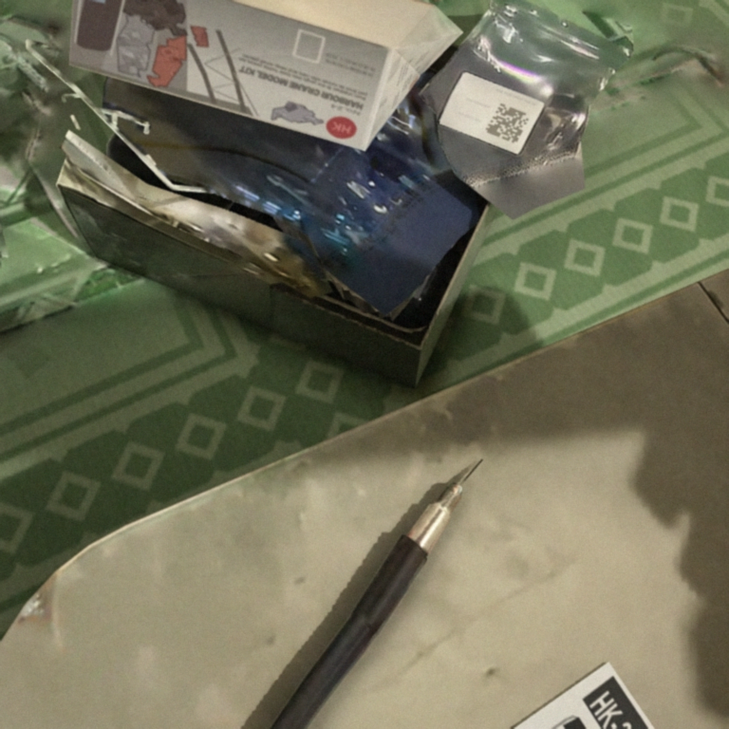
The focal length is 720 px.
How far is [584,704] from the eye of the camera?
0.605ft

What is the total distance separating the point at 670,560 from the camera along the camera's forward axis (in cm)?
20.1

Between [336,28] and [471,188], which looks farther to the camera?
[471,188]

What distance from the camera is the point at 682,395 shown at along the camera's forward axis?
22.1 cm

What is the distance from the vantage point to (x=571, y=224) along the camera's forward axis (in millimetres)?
525

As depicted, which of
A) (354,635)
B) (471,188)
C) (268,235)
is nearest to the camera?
(354,635)

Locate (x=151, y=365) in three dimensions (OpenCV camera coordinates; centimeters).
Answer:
(-14.2, 0.1, 47.8)

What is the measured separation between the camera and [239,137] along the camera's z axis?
1.244 feet

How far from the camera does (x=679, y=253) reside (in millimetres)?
515

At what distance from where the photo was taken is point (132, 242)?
461 mm

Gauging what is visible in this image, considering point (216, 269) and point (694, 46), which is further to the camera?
point (694, 46)

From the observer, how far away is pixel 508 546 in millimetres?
202

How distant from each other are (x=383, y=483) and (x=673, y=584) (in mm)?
85

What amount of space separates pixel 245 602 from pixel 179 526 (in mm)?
29

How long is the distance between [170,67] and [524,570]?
0.27 meters

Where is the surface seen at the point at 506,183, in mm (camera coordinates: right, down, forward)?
(91, -115, 458)

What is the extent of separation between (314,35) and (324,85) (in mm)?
21
